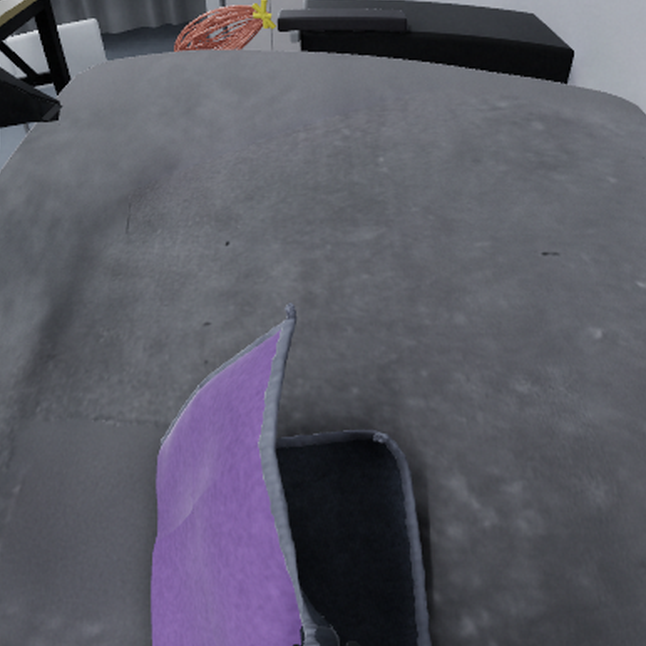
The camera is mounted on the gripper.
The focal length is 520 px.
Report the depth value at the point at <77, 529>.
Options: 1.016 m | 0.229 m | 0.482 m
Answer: 0.229 m
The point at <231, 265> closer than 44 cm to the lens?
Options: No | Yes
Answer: Yes
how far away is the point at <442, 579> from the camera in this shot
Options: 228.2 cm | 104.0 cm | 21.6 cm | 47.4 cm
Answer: 21.6 cm
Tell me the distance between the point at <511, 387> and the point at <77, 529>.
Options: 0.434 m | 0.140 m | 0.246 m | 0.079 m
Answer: 0.246 m
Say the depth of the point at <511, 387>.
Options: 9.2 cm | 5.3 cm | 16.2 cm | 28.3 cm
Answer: 28.3 cm
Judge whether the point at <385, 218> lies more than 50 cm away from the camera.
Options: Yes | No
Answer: No
